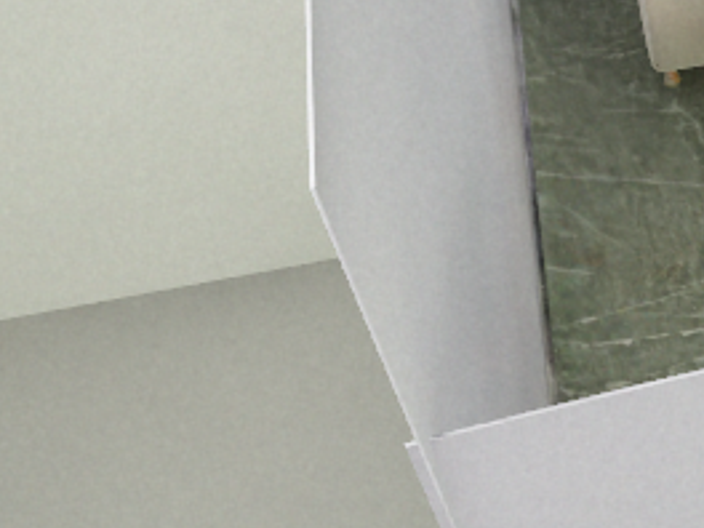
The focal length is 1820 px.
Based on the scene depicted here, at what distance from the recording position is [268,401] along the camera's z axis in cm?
319.2

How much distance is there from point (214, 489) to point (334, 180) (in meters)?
2.19

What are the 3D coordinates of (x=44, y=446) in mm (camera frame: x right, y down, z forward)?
(-528, 314, 3241)

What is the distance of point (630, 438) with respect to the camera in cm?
125.8

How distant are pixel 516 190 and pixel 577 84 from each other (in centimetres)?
36.7

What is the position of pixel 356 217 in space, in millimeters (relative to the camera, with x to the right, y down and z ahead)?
(2, -27, 1042)

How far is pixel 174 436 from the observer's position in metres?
3.19

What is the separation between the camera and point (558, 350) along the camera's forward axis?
2254mm

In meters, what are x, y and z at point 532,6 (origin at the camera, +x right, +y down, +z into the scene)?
(0.254, -0.365, 2.566)

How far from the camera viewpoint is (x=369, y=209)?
1098 millimetres

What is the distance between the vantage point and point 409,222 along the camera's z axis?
1278 millimetres

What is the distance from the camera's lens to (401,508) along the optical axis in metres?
3.02

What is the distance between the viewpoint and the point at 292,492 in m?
3.09

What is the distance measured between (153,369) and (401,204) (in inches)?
81.77

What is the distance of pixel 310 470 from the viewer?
3100 mm

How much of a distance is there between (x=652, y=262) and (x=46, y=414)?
4.477ft
